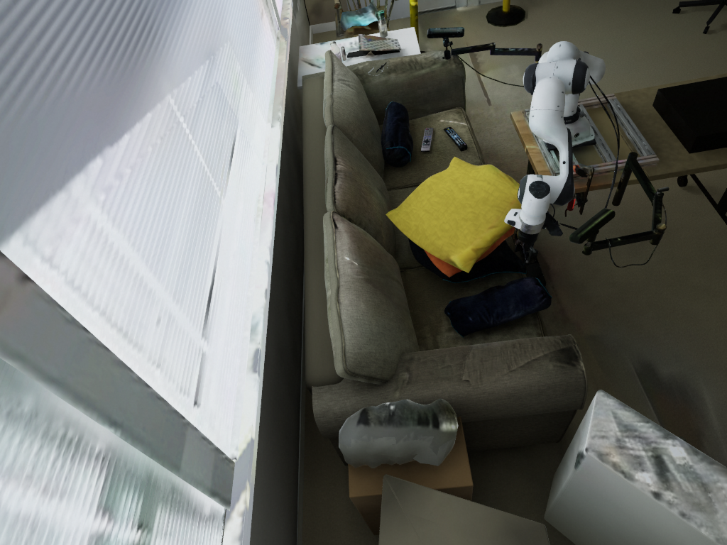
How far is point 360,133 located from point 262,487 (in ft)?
5.52

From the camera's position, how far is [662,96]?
2254mm

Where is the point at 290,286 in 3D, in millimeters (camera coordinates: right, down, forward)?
(-378, 71, 2566)

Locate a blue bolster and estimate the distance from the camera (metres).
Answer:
(396,129), 2.760 metres

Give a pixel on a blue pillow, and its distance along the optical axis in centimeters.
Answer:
[493,314], 200.4 centimeters

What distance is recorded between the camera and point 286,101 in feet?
10.26

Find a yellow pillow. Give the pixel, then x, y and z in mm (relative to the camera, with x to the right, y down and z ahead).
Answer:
(448, 230), at (339, -169, 1992)

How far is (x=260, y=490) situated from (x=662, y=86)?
2552 millimetres

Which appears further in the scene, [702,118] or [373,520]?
[702,118]

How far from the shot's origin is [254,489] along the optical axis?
1668 mm

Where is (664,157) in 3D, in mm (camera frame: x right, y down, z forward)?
(1289, -490, 2133)

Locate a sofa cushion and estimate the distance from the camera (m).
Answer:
(373, 354), 1.644 m

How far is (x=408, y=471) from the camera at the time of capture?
163.4 cm

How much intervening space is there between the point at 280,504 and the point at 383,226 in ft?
4.02

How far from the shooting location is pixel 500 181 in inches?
78.01

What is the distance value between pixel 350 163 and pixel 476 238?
686 millimetres

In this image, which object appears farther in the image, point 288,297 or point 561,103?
point 288,297

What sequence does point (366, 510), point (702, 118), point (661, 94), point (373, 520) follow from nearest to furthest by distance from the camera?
point (366, 510) < point (373, 520) < point (702, 118) < point (661, 94)

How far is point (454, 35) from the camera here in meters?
2.35

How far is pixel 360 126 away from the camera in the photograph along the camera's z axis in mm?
2535

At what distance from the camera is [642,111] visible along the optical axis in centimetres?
233.2
